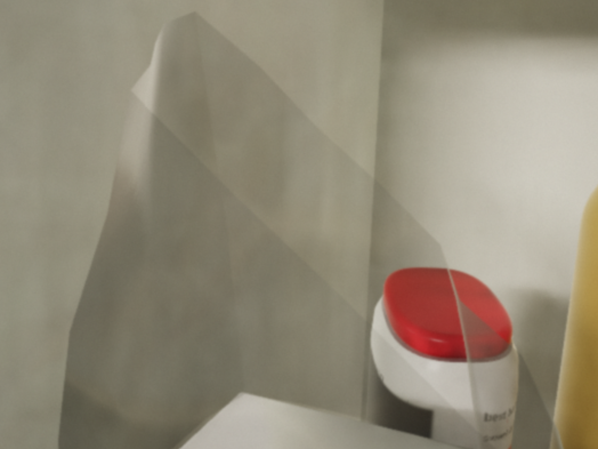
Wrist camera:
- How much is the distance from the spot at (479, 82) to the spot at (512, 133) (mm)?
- 23 mm
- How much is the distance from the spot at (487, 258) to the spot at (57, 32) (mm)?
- 202 mm
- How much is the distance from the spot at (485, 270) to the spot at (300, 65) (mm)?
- 121 mm
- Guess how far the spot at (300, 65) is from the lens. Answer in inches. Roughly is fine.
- 8 in
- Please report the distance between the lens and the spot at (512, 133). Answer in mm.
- 265 mm
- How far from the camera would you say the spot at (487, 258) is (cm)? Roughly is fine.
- 28 cm
